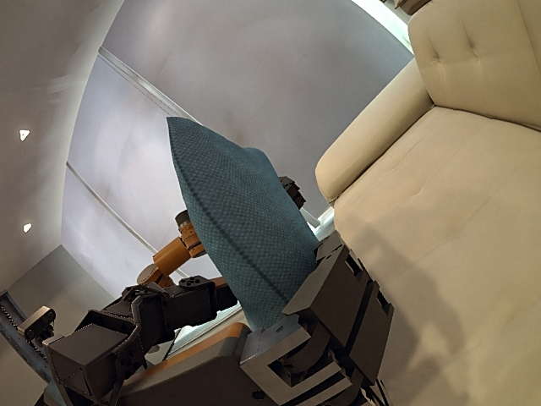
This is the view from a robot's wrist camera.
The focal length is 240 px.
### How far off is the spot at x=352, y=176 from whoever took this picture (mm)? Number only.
928

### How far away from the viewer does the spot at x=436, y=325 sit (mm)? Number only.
240

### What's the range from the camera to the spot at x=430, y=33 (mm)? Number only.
462

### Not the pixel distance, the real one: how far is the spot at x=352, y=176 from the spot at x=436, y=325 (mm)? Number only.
748

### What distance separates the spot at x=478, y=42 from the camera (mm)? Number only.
285

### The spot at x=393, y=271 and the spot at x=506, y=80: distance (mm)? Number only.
461

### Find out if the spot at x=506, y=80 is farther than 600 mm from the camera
no

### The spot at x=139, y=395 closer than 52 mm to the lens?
no

